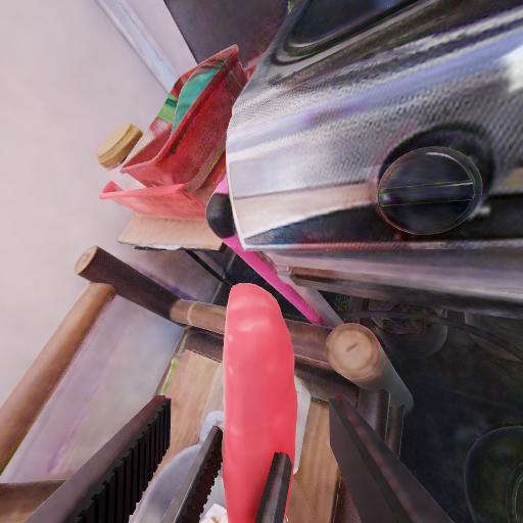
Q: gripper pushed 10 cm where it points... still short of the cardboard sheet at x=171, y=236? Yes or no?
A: yes
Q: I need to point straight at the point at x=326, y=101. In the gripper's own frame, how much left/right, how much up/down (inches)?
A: The in-plane displacement from the gripper axis to the point at x=326, y=101 amounts to 1.7 in to the right and 6.7 in up.
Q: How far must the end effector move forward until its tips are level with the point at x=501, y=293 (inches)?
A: 2.3 in in the pointing direction.
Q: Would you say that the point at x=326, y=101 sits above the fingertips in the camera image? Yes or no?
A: Yes.
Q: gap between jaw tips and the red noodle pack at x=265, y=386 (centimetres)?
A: Around 2.8 cm to the red noodle pack at x=265, y=386.
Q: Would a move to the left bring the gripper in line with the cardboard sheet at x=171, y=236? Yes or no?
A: yes
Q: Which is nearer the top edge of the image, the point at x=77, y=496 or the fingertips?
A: The fingertips are nearer the top of the image than the point at x=77, y=496.
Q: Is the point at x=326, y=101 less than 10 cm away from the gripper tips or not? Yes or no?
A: no
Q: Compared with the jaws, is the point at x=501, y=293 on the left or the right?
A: For the point at x=501, y=293, it's right.
